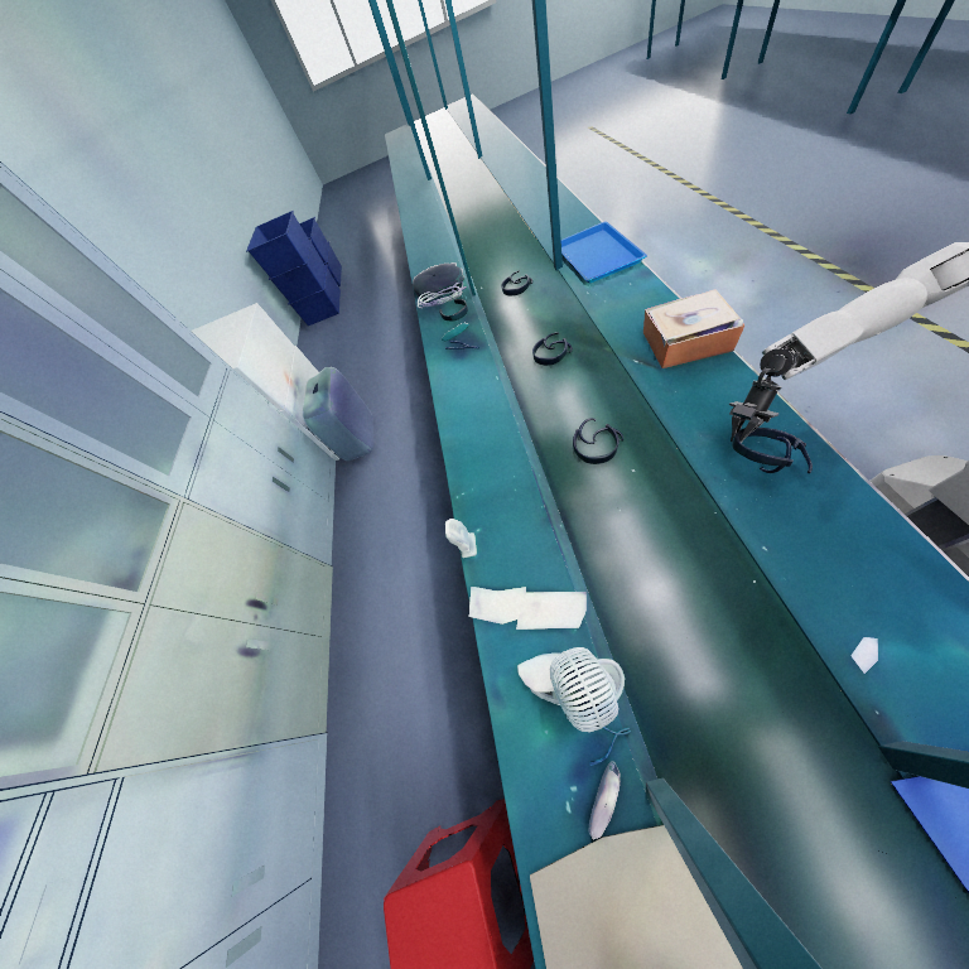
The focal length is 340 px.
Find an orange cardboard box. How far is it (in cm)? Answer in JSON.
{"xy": [726, 343], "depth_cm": 115.7}
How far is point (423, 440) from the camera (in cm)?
240.4
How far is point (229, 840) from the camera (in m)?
1.087
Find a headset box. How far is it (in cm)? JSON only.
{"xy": [708, 304], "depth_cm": 117.6}
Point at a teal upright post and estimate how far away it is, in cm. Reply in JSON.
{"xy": [739, 919], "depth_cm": 28.0}
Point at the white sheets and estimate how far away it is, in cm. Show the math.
Pixel: (493, 604)
Edge pixels: (469, 608), (586, 608)
Size in the image = 586 - 469 = 117 px
True size: about 32.3 cm
Distance from the camera = focal length * true size / size in the image = 340 * 32.3 / 117 = 93.9 cm
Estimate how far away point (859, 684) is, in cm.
69.5
